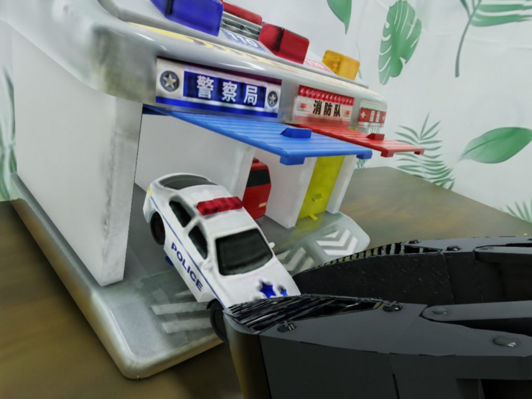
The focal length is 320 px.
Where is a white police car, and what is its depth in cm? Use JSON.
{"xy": [191, 240], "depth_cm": 14.2}
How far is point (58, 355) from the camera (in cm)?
13.6
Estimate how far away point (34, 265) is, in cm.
17.9
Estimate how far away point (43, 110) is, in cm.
17.0
